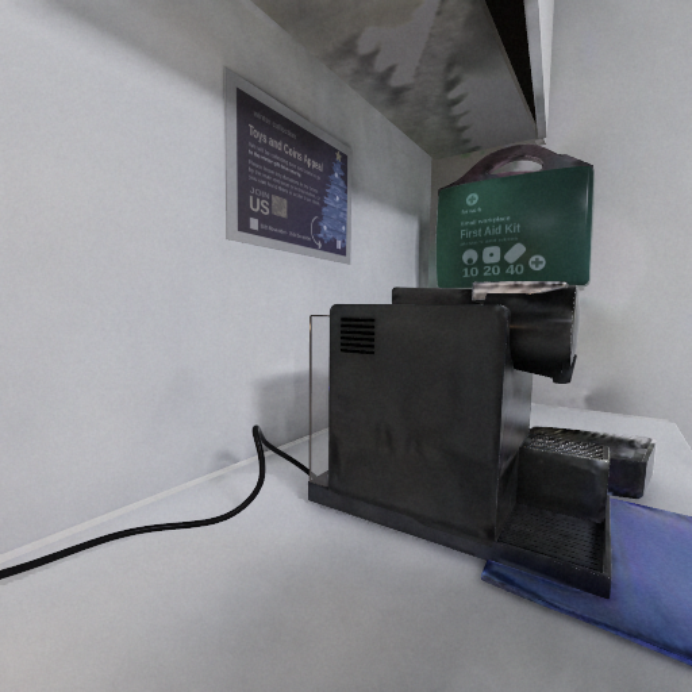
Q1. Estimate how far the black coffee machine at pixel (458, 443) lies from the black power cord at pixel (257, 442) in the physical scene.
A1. 213 millimeters

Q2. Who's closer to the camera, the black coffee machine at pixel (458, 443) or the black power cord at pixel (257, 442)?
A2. the black coffee machine

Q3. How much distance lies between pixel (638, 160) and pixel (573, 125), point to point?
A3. 169 millimeters

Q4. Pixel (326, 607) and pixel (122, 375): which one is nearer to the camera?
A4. pixel (326, 607)

